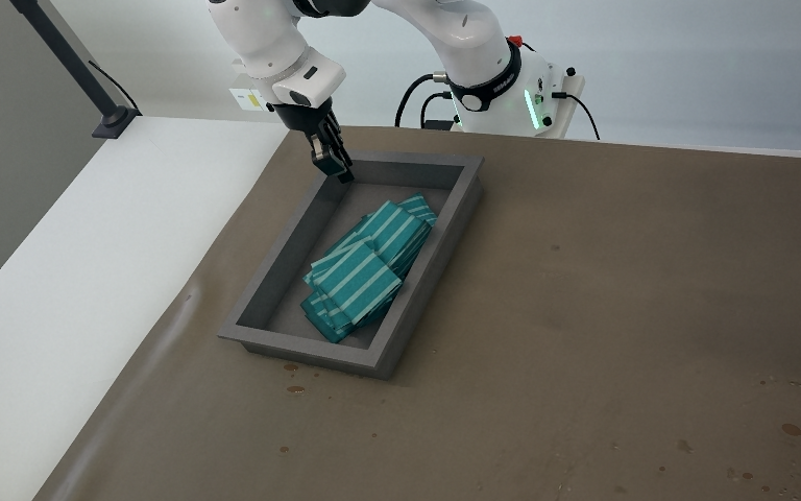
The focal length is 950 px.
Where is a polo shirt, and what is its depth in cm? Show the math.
Pixel: (356, 259)
Opposite edges: (311, 323), (431, 210)
Size in pixels = √((431 - 311)² + (323 - 210)²) = 165 px
Actual size ≈ 24.3 cm
Depth = focal length · actual size / size in pixels = 950 · 24.3 / 165 = 139.9 cm
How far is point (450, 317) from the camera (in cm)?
129.2
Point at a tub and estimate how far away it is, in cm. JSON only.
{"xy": [375, 346], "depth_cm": 122.7}
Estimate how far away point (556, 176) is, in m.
1.391
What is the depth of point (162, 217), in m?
1.708
